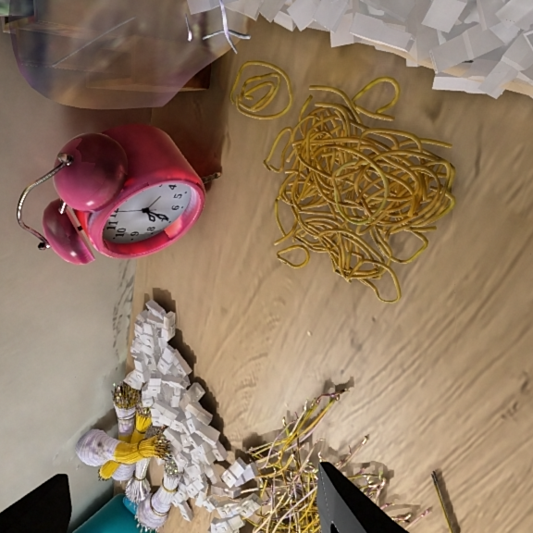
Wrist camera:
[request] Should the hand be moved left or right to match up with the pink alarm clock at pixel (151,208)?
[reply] Left.
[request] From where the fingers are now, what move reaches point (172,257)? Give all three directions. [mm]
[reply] Left: 43 mm, up: 6 mm, forward: 260 mm.
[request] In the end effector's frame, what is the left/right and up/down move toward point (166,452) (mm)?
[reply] Left: 60 mm, down: 218 mm.
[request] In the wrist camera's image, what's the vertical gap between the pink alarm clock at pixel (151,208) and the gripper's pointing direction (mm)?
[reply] Up: 59 mm.
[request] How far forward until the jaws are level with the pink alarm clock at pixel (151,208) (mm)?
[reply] Roughly 191 mm.
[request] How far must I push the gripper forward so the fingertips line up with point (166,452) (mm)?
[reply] Roughly 270 mm.
